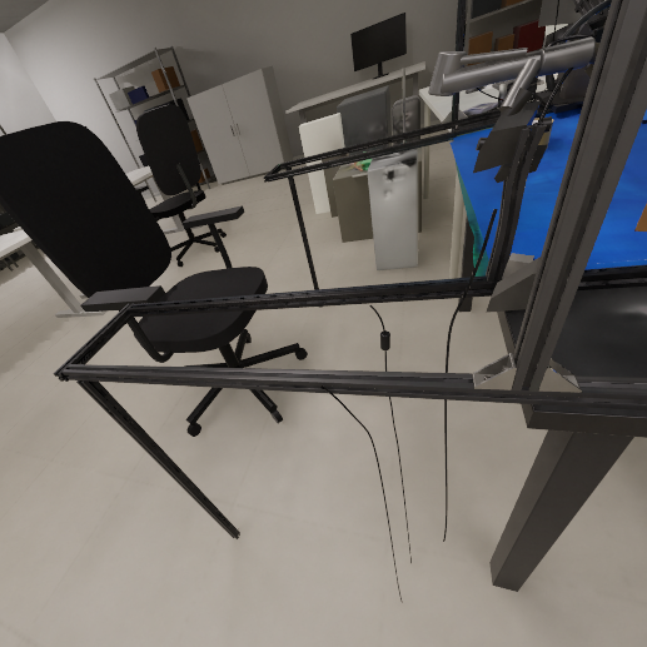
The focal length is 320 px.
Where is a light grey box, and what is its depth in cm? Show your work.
Pixel: (388, 223)
Endpoints: (370, 208), (417, 208)
Size in the image = 417 - 370 = 47 px
Physical size: about 23.6 cm
Distance = focal length * physical size / size in the image = 320 * 23.6 / 47 = 160.7 cm
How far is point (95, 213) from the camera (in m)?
1.085
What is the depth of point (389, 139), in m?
1.185
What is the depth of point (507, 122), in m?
0.319
